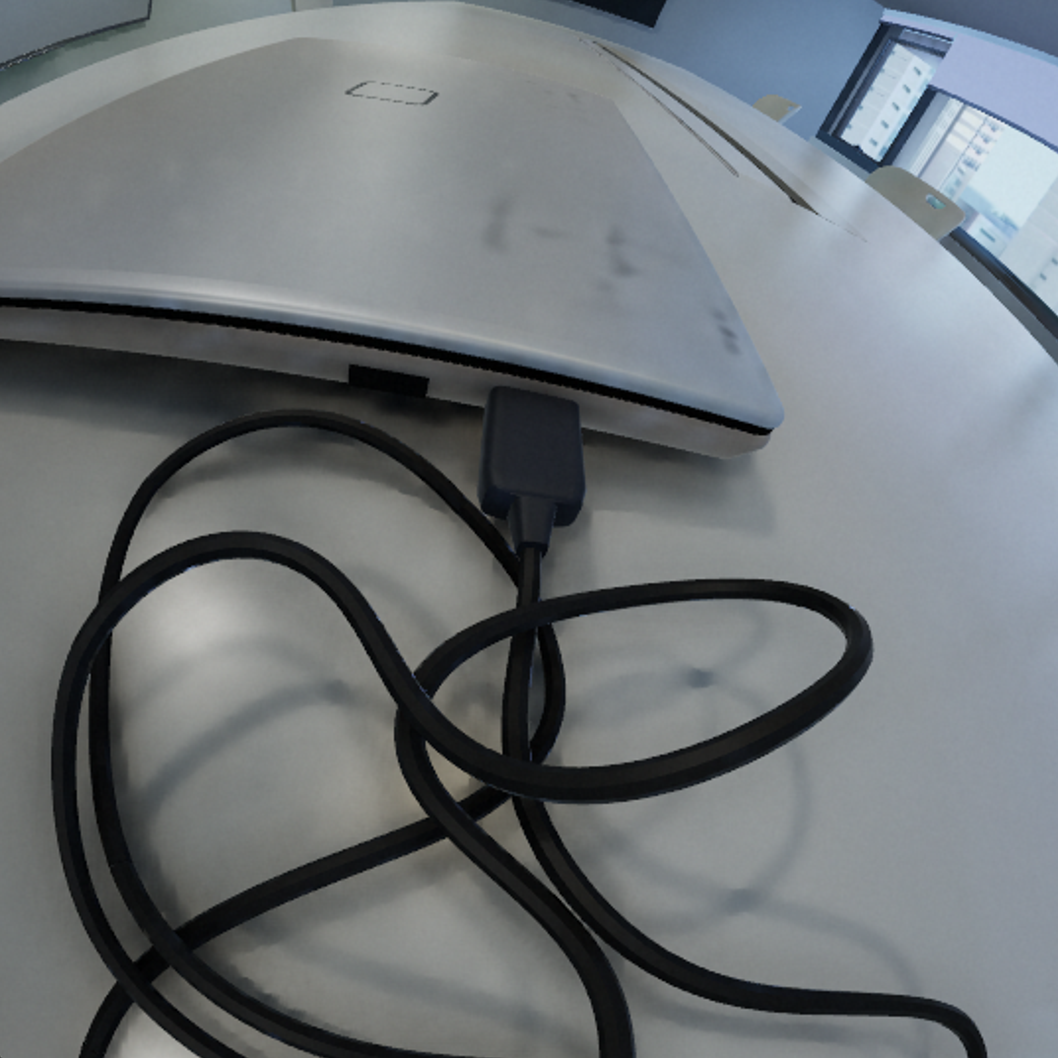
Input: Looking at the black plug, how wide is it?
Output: It measures about 0.015 m.
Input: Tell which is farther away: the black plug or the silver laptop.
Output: Looks like the silver laptop.
